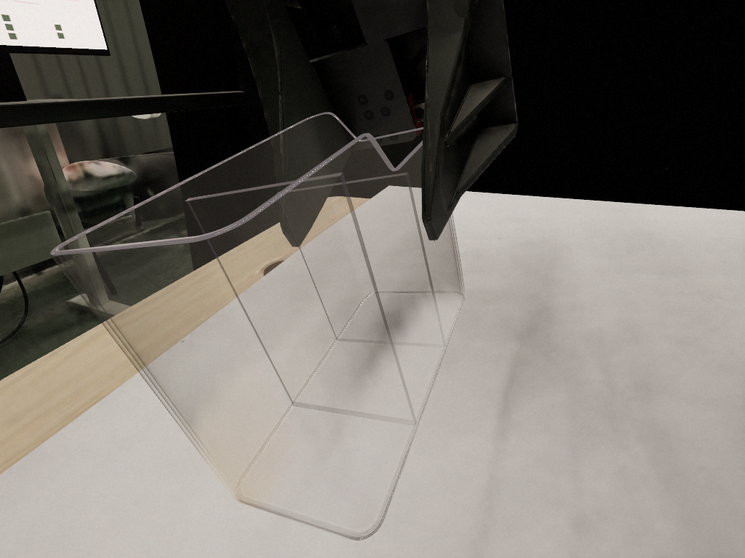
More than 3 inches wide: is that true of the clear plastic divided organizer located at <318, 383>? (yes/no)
yes

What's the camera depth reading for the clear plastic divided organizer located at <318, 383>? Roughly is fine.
roughly 4 inches

